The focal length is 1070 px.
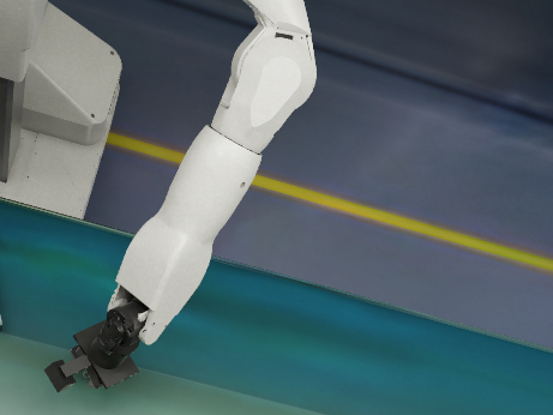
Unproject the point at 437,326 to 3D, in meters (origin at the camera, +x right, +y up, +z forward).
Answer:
(0.307, -0.228, 2.035)

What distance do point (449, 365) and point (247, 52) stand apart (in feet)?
2.58

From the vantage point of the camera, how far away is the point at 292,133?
120.33 inches

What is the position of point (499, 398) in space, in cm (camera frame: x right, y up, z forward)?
(42.0, -36.0, 200.6)

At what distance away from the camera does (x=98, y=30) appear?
303.3 cm

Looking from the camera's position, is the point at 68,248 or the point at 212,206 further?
the point at 68,248

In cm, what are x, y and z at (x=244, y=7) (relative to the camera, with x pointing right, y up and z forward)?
(-9.6, 59.2, 319.2)

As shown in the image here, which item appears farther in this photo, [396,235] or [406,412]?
[396,235]

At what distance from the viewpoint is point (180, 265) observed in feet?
5.17

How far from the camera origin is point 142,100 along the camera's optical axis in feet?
9.77

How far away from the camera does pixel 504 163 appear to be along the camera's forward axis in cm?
320.2

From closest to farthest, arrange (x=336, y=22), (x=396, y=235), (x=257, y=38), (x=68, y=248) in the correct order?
(x=257, y=38), (x=68, y=248), (x=396, y=235), (x=336, y=22)

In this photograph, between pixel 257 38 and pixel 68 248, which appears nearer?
pixel 257 38

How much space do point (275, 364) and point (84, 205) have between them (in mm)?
821

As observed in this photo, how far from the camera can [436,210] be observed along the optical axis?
3.07 metres

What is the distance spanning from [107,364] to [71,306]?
0.21 m

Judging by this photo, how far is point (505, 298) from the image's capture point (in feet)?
9.89

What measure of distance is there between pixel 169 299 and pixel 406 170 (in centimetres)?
161.9

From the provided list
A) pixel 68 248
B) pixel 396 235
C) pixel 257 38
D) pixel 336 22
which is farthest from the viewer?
pixel 336 22

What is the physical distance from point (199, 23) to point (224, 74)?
18.0 cm

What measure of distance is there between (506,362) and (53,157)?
3.891 ft

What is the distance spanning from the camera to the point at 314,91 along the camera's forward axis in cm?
313.4

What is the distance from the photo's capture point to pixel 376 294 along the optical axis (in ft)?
9.57
